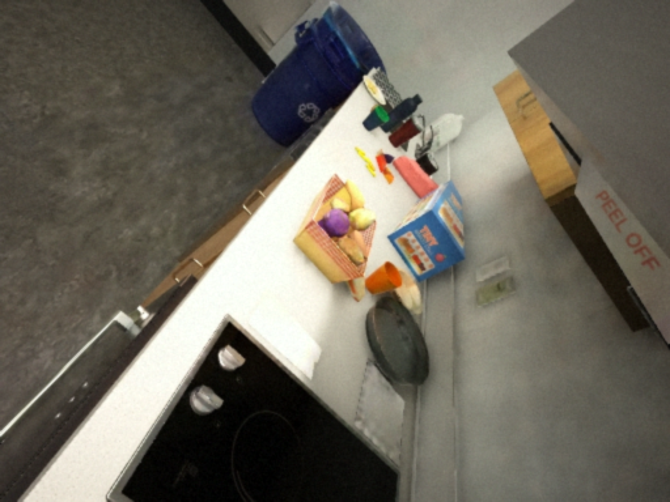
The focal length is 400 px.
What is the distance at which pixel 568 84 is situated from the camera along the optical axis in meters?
0.334

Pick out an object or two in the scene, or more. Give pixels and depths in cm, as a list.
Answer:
- checkered container [318,249]: 92.2 cm
- play food box [435,225]: 128.5 cm
- flat sheet [381,413]: 88.2 cm
- white paper [270,318]: 76.6 cm
- dark pan [386,337]: 104.4 cm

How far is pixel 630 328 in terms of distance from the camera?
2.613 ft

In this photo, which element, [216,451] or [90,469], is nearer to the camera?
[90,469]

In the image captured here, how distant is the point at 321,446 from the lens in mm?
706

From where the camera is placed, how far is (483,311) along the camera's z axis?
113.0cm

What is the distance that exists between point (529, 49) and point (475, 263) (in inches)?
35.99

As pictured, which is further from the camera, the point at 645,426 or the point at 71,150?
the point at 71,150

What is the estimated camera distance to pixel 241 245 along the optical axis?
0.807 m

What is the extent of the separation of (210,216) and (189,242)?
0.232 m

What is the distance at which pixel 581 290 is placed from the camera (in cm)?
94.8

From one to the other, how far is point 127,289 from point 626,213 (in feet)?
5.272

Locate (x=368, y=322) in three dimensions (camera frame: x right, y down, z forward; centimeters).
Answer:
(8.2, 17.5, 98.4)

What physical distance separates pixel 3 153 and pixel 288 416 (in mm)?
1465

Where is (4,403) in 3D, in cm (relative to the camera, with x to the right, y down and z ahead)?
(-91.1, 42.0, 110.7)

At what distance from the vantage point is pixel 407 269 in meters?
1.362

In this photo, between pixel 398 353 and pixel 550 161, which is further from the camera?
pixel 398 353

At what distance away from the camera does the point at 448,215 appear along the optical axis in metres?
1.390
